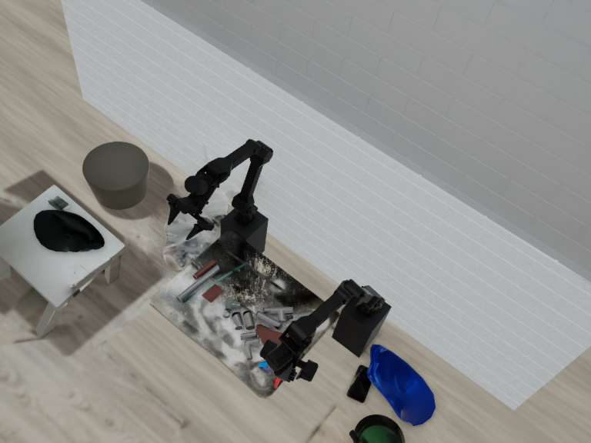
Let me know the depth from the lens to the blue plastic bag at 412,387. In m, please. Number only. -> 2.3
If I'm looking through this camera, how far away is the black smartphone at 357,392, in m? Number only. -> 2.3
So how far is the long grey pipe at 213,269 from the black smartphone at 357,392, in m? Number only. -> 0.7
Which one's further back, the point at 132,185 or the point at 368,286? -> point at 132,185
